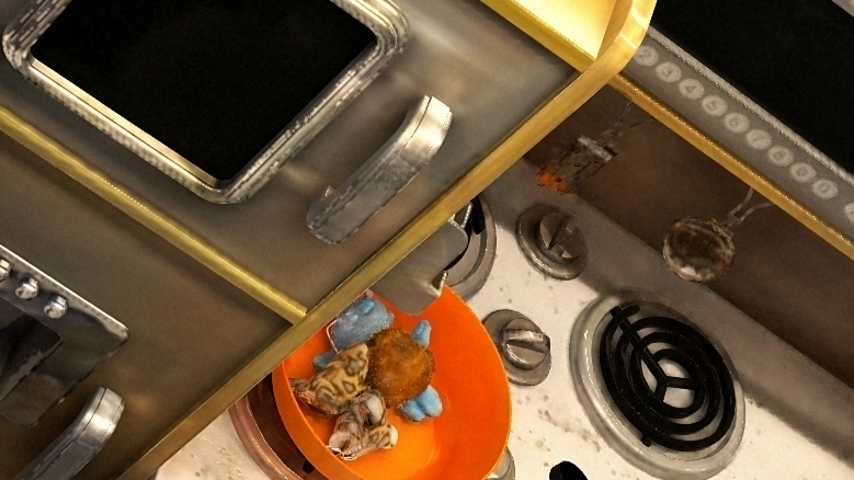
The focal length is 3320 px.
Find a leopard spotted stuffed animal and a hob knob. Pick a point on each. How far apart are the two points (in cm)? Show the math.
Leopard spotted stuffed animal: at (352, 422), depth ~ 189.5 cm
Hob knob: at (520, 336), depth ~ 203.7 cm
Offset across the image ~ 10.6 cm
Depth offset = 203.7 - 189.5 = 14.2 cm
Distance = sqrt(offset across the image**2 + depth offset**2) = sqrt(10.6**2 + 14.2**2) = 17.7 cm
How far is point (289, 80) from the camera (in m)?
1.596
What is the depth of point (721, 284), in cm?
218.6
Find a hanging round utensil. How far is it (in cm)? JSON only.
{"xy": [702, 240], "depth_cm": 208.1}
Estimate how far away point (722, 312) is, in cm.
218.4
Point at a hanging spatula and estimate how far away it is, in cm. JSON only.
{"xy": [605, 153], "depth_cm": 204.4}
